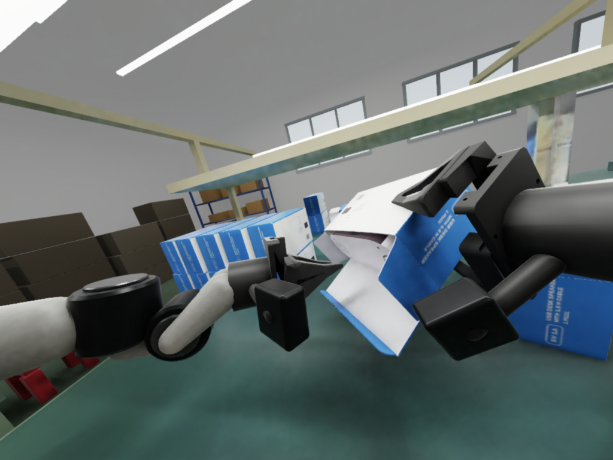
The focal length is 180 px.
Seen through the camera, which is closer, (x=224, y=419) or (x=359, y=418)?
(x=359, y=418)

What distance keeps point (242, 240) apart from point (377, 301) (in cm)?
32.8

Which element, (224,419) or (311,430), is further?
(224,419)

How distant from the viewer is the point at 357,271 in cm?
31.1

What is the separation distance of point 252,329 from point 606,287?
0.519 meters

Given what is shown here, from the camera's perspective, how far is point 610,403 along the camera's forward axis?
178 millimetres

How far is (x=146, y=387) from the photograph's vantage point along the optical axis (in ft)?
1.054

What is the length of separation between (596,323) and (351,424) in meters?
0.307

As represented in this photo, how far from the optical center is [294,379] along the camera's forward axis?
0.273 meters

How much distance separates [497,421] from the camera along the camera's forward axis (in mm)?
185

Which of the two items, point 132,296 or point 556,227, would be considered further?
point 132,296

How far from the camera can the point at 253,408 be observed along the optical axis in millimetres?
248

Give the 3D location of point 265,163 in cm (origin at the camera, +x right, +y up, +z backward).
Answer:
(-11.7, 19.1, -50.6)

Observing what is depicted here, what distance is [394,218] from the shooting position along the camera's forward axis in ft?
0.613

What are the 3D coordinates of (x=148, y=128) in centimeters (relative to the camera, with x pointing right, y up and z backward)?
(-47.3, 30.3, -52.9)

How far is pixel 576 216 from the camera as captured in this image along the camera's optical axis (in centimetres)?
9.6

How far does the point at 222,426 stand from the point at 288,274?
23.4 cm
